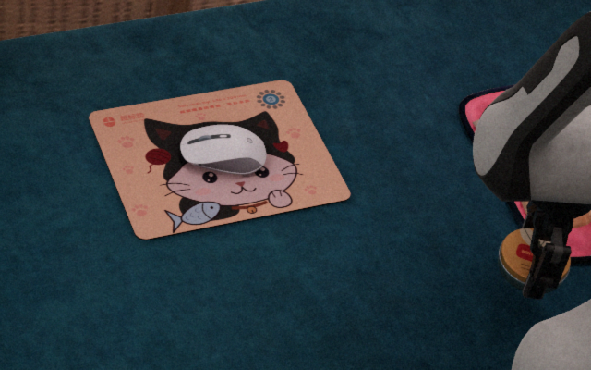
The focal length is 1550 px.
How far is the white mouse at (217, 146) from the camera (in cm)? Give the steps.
Real span ≈ 9.8 cm
Opposite edges: (182, 139), (265, 156)
Apparent span = √((265 - 182)² + (156 - 139)²) = 85 px
Distance = focal length × real span / apparent span = 1550 × 9.8 / 85 = 178.7 cm
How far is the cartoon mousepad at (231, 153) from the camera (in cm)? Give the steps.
Real span ≈ 25.6 cm
Opposite edges: (111, 177), (320, 136)
Apparent span = √((320 - 111)² + (177 - 136)²) = 213 px
Distance = focal length × real span / apparent span = 1550 × 25.6 / 213 = 186.3 cm
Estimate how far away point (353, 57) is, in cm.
194.2
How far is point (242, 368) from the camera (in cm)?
158.6
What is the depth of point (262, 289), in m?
1.66
